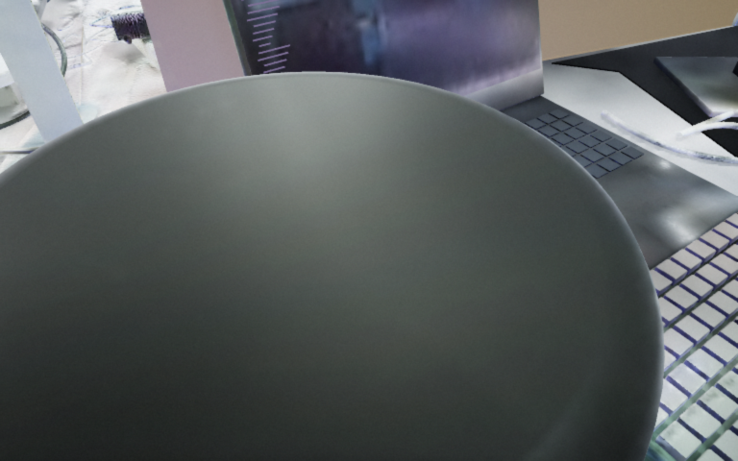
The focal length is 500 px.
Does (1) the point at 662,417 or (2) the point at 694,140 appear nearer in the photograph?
(1) the point at 662,417

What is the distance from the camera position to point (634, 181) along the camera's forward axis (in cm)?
46.2

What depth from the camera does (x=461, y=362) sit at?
0.03 metres

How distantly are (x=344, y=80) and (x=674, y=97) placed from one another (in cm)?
69.4

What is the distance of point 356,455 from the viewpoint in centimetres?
3.0

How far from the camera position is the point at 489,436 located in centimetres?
3.0

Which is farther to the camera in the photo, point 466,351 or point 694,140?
point 694,140

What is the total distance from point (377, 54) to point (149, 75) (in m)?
0.39

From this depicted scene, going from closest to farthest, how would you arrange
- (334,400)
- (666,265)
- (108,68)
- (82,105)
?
1. (334,400)
2. (666,265)
3. (82,105)
4. (108,68)

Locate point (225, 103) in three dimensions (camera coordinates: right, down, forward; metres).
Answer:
(-0.018, -0.016, 0.062)

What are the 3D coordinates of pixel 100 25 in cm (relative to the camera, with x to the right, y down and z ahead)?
(-37.7, -28.8, 70.8)

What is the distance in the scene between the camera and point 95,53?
751 mm

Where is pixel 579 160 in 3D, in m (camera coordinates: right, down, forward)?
(0.203, -0.067, 0.486)

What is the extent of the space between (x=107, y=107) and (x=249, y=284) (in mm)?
681

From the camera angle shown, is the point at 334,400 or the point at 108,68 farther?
the point at 108,68

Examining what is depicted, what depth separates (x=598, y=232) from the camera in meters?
0.04

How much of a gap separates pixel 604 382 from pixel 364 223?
2.3 centimetres

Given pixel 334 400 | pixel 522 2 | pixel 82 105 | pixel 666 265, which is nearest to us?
pixel 334 400

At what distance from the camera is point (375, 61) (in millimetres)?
460

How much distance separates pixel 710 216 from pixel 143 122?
19.02 inches

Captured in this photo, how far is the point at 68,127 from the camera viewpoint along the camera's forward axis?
1.577ft

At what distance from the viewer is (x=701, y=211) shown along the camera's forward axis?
430mm

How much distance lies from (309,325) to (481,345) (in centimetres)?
1.2
